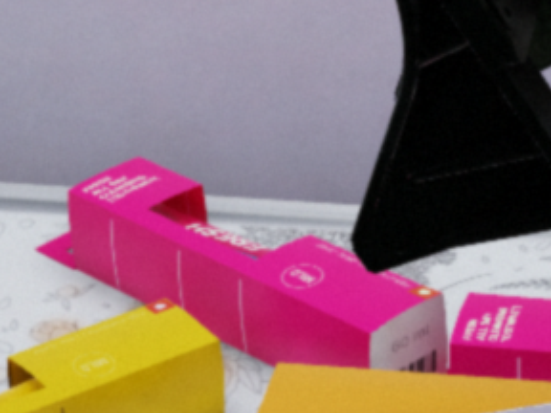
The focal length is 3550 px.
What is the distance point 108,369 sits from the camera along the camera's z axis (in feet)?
3.912

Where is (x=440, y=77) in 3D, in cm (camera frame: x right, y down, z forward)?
(4.4, -3.4, 94.9)

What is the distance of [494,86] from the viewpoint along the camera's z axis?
947mm

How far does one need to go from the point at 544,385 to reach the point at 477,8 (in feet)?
0.834

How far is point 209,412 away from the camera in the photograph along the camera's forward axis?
3.991ft

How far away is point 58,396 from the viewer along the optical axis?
3.872 ft

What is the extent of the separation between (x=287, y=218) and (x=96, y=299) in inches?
3.47

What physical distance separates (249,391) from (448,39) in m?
0.336

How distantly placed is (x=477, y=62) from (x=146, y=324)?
301 mm

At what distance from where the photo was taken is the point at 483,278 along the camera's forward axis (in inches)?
51.17

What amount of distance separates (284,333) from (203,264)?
0.043 metres

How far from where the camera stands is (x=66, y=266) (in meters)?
1.323

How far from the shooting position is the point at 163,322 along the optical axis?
1.217m

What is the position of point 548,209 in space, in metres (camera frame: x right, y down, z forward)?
(0.073, 0.001, 0.955)

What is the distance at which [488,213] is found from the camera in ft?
3.185

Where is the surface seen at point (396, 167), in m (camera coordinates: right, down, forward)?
(0.033, -0.011, 0.969)

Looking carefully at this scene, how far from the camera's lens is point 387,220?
3.215ft
